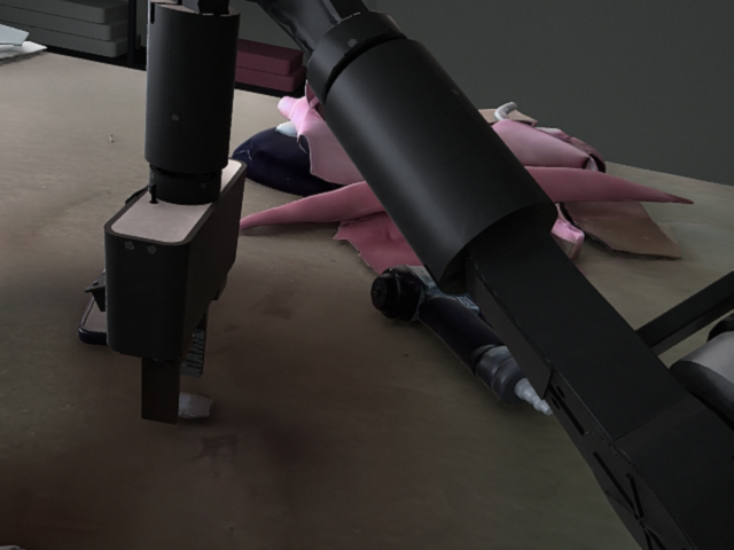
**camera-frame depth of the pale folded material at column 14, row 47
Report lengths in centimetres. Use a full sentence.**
The pale folded material at column 14, row 47 is at a depth of 135.3 cm.

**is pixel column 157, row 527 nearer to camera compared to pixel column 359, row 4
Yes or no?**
No.

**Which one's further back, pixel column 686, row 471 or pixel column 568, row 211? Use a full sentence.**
Between pixel column 568, row 211 and pixel column 686, row 471, the one that lies farther from the camera is pixel column 568, row 211.

